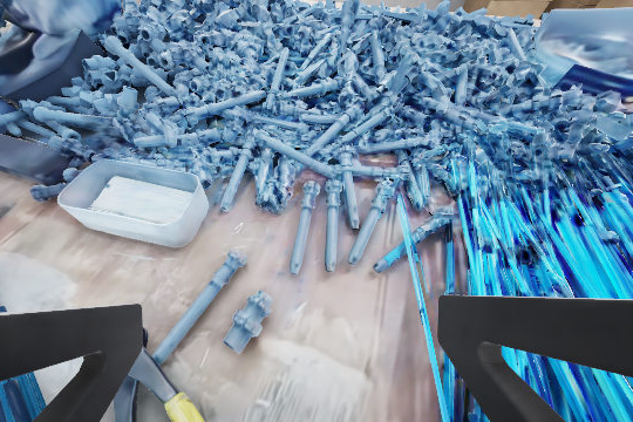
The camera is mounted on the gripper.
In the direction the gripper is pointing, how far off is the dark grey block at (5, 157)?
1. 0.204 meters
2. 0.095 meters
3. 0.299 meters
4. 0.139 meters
1
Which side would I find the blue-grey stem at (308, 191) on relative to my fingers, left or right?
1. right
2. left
1
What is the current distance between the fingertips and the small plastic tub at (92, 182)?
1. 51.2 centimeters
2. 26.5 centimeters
2
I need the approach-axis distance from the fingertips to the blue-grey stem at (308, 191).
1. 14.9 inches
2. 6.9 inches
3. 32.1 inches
2
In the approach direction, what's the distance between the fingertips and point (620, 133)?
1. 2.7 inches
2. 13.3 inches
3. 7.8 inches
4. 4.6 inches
4
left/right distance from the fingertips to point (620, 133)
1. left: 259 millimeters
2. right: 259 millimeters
2
